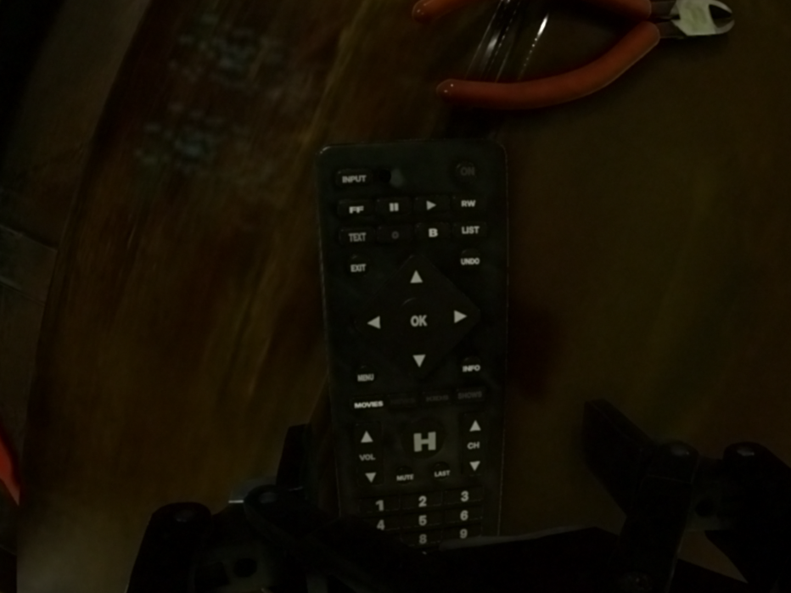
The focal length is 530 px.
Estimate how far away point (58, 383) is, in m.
0.35
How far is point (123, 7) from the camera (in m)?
0.44
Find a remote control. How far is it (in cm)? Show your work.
Position in the image: (407, 305)
Edge pixels: (325, 350), (506, 343)
Size in the image = sqrt((506 - 325)^2 + (350 - 343)^2) = 181 px
Real size ≈ 5.3 cm
Depth = focal length * real size / size in the image = 530 * 5.3 / 181 = 15.5 cm
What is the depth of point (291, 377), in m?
0.19
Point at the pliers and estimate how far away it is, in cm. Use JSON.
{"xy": [636, 42], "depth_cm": 14.0}
